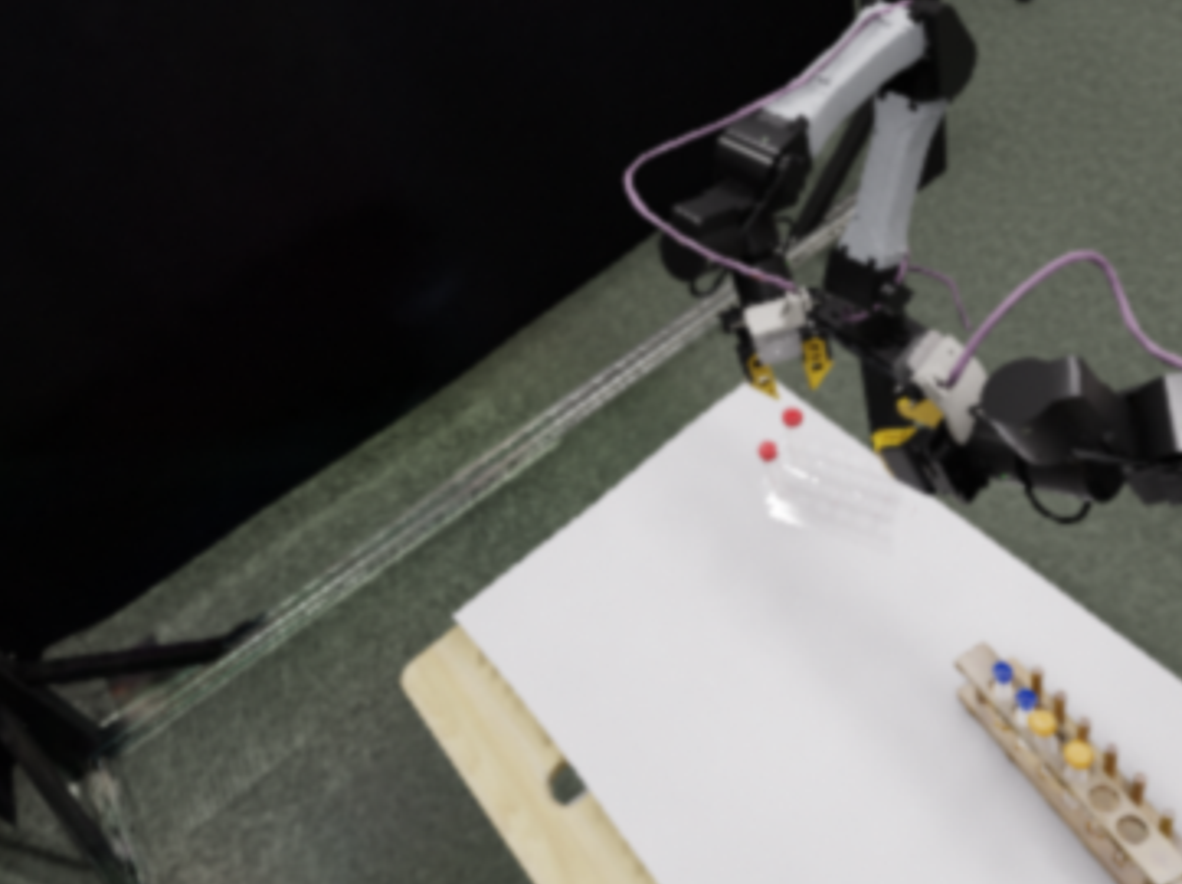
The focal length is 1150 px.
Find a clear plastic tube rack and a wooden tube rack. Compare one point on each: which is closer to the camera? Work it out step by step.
Clear plastic tube rack: pixel (836, 502), depth ≈ 123.7 cm
Wooden tube rack: pixel (1167, 869), depth ≈ 91.7 cm
Compare the depths: 91.7 < 123.7
Closer to the camera: wooden tube rack
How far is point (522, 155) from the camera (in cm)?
208.9
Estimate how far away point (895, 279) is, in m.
1.32
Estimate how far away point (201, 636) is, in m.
2.27
